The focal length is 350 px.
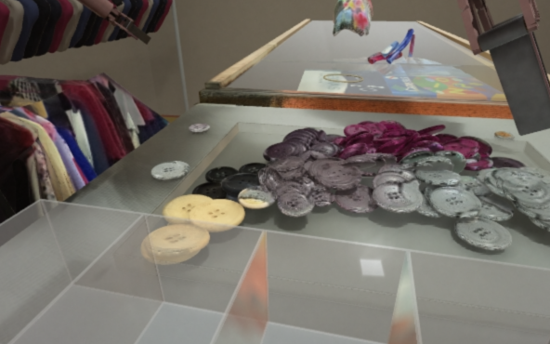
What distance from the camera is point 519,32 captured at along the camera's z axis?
0.617ft

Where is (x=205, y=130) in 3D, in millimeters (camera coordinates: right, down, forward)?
(-65, -39, 333)

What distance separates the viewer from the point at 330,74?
20.08 inches

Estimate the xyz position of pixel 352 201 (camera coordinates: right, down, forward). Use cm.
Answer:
(4.7, 1.8, 21.1)

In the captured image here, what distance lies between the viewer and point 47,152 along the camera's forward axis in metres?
1.14

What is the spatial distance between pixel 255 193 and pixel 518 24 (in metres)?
0.17

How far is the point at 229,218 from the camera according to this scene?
0.19 meters

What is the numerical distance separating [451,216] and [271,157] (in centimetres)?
12.0

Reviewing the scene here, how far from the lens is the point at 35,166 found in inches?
43.47

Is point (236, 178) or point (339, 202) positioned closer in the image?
point (339, 202)

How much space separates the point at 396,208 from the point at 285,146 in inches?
3.99

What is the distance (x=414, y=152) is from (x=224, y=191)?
12.3 centimetres

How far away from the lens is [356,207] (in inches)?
8.06

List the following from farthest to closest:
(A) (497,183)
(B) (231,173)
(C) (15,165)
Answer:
(C) (15,165) > (B) (231,173) > (A) (497,183)

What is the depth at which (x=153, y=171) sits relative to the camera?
25.5 cm

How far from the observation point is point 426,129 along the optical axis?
26.2 cm

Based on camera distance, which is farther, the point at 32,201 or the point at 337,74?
the point at 32,201
